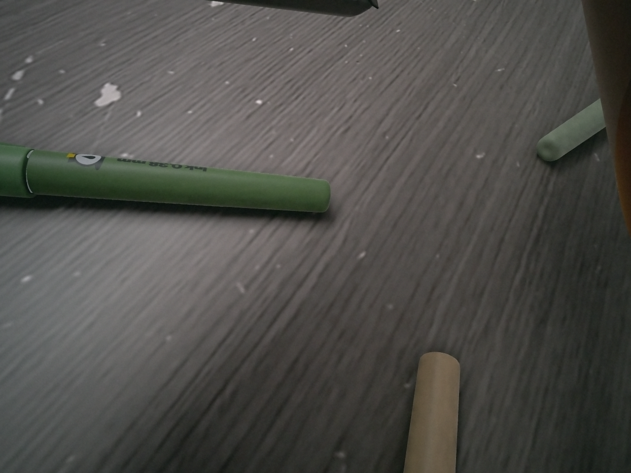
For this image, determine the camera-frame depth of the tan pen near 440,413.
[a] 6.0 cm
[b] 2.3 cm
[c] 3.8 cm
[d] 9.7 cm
[d]
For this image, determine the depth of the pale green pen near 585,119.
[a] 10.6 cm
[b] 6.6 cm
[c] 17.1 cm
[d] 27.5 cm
[c]
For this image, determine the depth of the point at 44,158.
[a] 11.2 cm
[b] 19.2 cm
[a]
